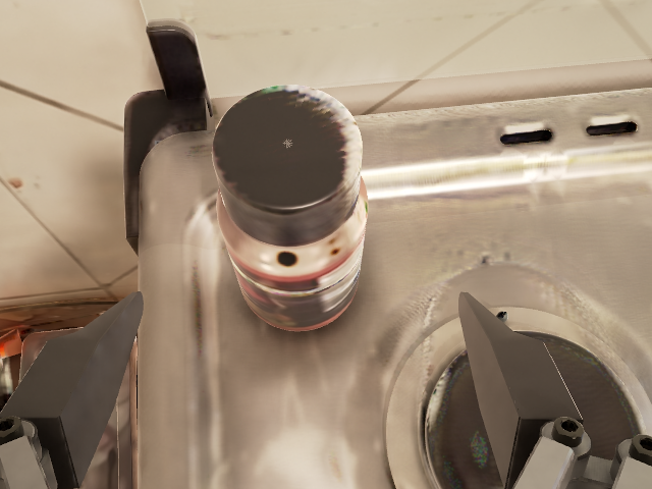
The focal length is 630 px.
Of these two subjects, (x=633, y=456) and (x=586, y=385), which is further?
(x=586, y=385)

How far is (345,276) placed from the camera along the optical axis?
0.226 meters

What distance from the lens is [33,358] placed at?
32.95 inches

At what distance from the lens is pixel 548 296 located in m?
0.267

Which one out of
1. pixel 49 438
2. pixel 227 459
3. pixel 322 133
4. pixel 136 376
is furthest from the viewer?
pixel 136 376

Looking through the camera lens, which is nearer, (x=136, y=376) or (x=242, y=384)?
(x=242, y=384)

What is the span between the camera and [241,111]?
0.603 ft

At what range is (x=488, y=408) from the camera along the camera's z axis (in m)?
0.148

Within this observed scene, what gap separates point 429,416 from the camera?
0.222 meters

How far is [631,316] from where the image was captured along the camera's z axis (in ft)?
0.878

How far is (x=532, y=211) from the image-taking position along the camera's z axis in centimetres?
28.8

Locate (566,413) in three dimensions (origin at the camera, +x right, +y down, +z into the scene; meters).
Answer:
(0.048, 0.033, 0.125)

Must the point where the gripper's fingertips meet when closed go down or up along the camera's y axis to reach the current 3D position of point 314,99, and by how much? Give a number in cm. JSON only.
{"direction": "up", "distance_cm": 5.3}

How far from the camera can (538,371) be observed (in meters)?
0.137

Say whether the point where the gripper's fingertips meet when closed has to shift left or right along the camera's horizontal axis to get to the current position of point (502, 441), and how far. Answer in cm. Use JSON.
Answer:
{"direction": "right", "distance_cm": 4.5}

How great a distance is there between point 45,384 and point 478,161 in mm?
213

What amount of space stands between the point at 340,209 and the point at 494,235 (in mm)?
122

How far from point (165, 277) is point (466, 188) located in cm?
14.0

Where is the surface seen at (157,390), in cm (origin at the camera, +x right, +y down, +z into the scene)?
(-6.6, 5.7, 24.6)

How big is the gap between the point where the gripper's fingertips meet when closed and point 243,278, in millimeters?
44

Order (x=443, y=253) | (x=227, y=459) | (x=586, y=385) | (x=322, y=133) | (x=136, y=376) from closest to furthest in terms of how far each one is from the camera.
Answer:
(x=322, y=133), (x=586, y=385), (x=227, y=459), (x=443, y=253), (x=136, y=376)

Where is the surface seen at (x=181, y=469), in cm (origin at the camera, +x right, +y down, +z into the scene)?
(-5.3, 8.3, 23.4)

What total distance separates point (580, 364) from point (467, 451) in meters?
0.053

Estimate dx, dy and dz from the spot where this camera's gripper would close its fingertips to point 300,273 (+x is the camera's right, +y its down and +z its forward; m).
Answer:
(-0.001, -0.001, 0.014)

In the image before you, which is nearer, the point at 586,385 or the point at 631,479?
the point at 631,479
